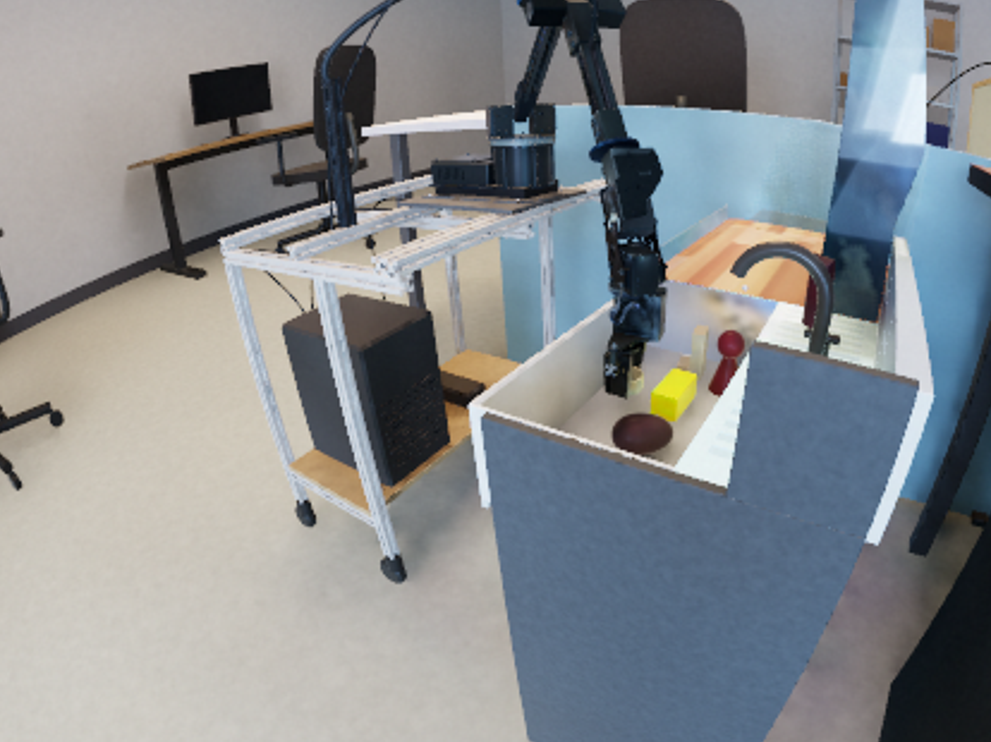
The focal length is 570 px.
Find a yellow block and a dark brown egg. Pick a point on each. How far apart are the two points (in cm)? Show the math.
Yellow block: at (676, 386), depth ~ 56.8 cm
Dark brown egg: at (633, 427), depth ~ 49.4 cm
Offset in the image plane ~ 6.5 cm
Depth offset = 56.8 - 49.4 = 7.4 cm
Straight-line distance = sqrt(offset in the image plane**2 + depth offset**2) = sqrt(6.5**2 + 7.4**2) = 9.8 cm
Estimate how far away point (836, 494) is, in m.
0.28
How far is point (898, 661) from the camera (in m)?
0.73
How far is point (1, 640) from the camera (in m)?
0.68
